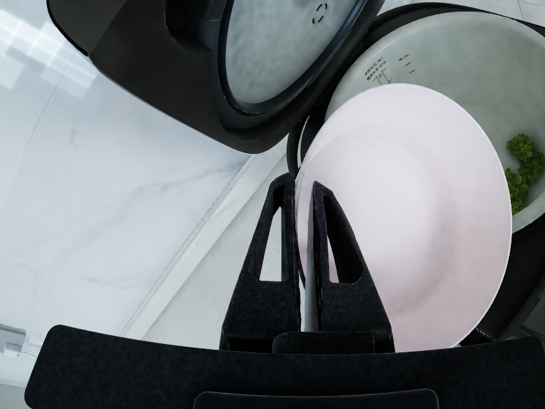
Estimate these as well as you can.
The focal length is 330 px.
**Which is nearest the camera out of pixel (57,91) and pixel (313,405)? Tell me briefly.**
Pixel (313,405) sits closer.

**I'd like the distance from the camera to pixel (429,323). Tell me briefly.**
14.0 cm or so.

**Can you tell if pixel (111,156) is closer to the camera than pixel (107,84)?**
No.

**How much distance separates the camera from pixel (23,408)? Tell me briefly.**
The camera is 51.4 cm from pixel (23,408).

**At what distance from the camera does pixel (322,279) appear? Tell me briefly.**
Maybe 7.8 cm.

